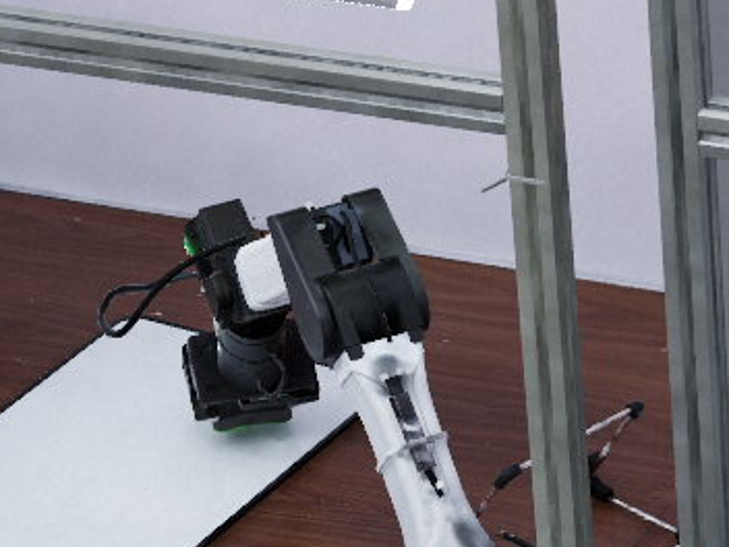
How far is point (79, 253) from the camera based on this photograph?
15.108ft

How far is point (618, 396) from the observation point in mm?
4291

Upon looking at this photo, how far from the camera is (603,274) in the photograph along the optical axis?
452.1 cm

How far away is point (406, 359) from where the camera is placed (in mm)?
3786

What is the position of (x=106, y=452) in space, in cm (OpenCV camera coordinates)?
(-22.6, 15.7, 426.9)

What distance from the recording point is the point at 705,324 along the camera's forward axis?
3.160 m

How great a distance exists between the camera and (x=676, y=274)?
10.338 ft

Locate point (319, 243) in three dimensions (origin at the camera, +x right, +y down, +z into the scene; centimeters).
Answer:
(-3.5, -2.3, 381.1)

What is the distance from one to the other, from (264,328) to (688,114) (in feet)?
3.472

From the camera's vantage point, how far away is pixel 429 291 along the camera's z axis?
14.720 feet

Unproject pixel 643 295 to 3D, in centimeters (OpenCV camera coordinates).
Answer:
(25.4, 2.0, 444.8)

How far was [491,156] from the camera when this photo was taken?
14.815ft

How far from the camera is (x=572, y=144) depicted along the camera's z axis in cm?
446.9
